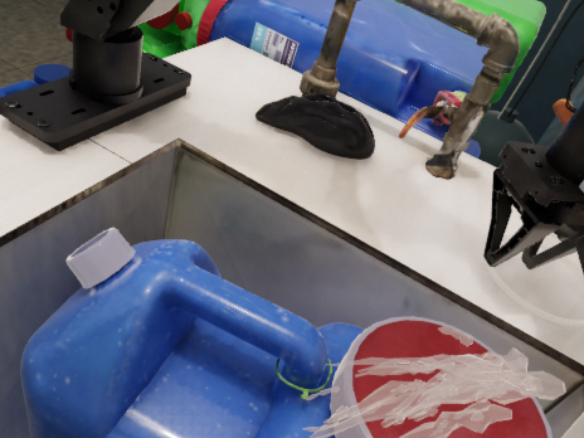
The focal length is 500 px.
1. Could you tell me how far apart pixel x=56, y=252 and pixel x=165, y=388 really are? Reply in plain English.
The estimated distance from pixel x=165, y=388 to pixel x=56, y=252 is 0.159 m.
2. I need the actual distance from pixel x=414, y=76 to the small whitish collar seen at x=115, y=248, not the on-screen one. Reply in plain English.
The real-world distance between pixel x=414, y=76 and the small whitish collar seen at x=115, y=248 is approximately 0.490 m.
3. Please determine whether pixel x=262, y=69 is closer to the camera than pixel x=165, y=388. Write 1 for yes and 0 for no.
0
4. Under 0.25 m from the camera, the small whitish collar seen at x=115, y=248? Write 1 for yes and 0 for no.
0
5. What's nearer the camera in this picture, pixel x=575, y=405 or pixel x=414, y=76? Reply in plain English.
Depth-wise, of pixel x=575, y=405 and pixel x=414, y=76, the nearer is pixel x=575, y=405.
6. Distance between pixel x=189, y=252 and pixel x=145, y=324 please
Reply in plain English.
Pixel x=145, y=324 lies at a distance from pixel x=189, y=252 of about 0.058 m.
7. Which one is closer up, pixel x=189, y=252 or pixel x=56, y=252? Reply in plain English.
Of pixel x=189, y=252 and pixel x=56, y=252, the lower depth value goes to pixel x=189, y=252.
